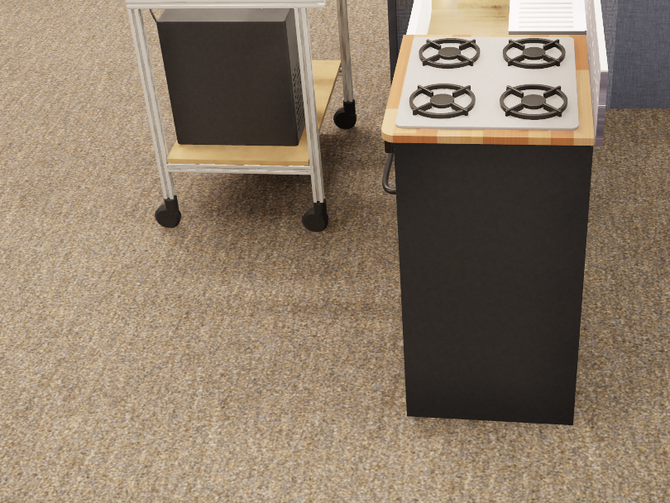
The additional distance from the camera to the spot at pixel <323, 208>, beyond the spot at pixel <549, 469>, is 0.51 m.
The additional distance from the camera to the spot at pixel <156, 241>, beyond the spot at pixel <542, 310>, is 0.63 m.
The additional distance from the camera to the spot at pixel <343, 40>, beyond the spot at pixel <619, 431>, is 0.70 m.
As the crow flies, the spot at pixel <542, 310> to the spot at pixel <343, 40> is 1.02 m.
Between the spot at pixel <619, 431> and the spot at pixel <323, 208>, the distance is 0.75 m.
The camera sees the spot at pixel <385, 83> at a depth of 2.72 m.
